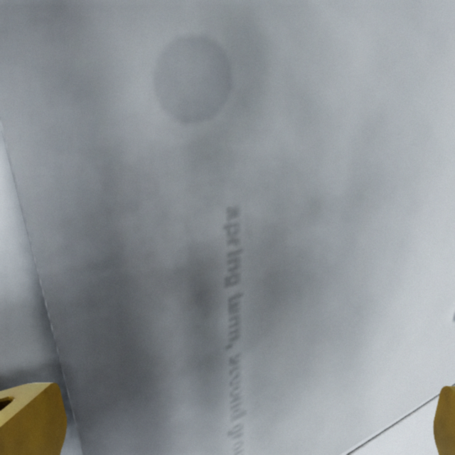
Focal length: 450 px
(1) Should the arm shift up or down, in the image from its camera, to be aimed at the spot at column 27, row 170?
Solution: Up.
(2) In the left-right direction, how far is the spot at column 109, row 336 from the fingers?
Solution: Left by 0.031 meters.
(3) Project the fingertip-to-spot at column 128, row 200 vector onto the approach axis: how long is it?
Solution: 0.019 meters.
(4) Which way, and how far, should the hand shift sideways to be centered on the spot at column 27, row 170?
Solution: Left by 0.040 meters.
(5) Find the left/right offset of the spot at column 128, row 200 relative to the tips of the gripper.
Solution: Left by 0.025 meters.
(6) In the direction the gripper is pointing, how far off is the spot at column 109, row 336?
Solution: 0.015 meters.
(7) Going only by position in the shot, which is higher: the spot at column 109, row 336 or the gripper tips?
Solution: The spot at column 109, row 336.
